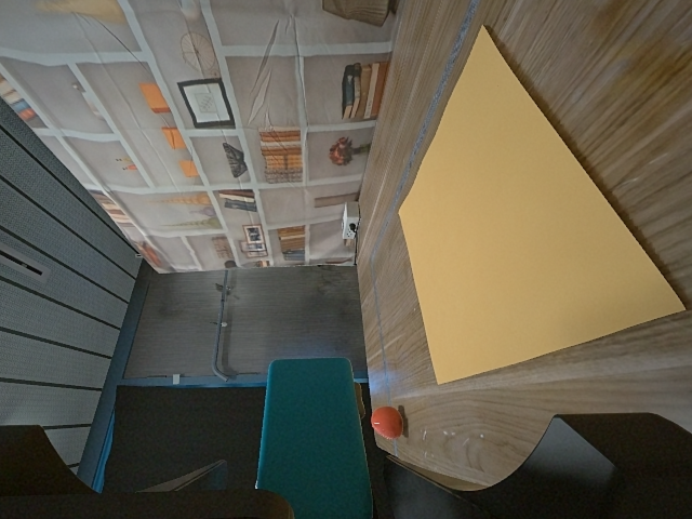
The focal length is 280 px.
Could you estimate how much farther the red ball near column 383, row 417 is from the camera than point column 455, row 327?
A) 18 cm
B) 10 cm
A) 18 cm

Can you tell how far point column 624, row 231 is from the camera?
A) 17 cm
B) 10 cm
C) 32 cm
D) 5 cm
A) 17 cm

From the camera, how far is the white power strip box near column 350, row 225?
A) 98 cm
B) 64 cm
C) 149 cm
D) 42 cm
A) 98 cm

Out of the yellow sheet near column 498, row 193 and point column 92, row 27, which one is the farther away?
A) the yellow sheet near column 498, row 193
B) point column 92, row 27
B) point column 92, row 27

From the camera, how far is point column 435, row 468?
A) 172 cm
B) 68 cm
C) 43 cm
D) 108 cm
C) 43 cm

